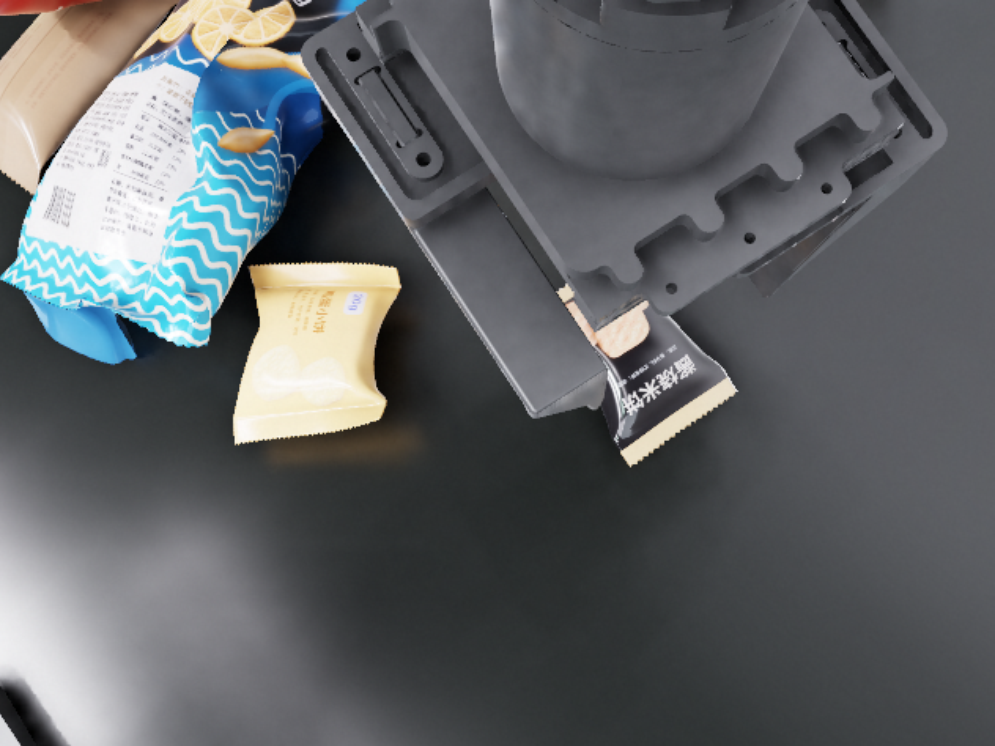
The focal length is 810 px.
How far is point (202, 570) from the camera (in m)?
0.332
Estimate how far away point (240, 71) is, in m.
0.325
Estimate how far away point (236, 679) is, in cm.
32.1
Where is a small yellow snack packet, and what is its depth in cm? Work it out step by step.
Position in the image: (318, 347)
Edge pixels: (309, 434), (325, 262)
Span in pixels = √((325 - 309)² + (434 - 262)²) = 173 px
Actual span ≈ 7.4 cm
Depth = focal length · actual span / span in pixels = 810 · 7.4 / 173 = 34.6 cm
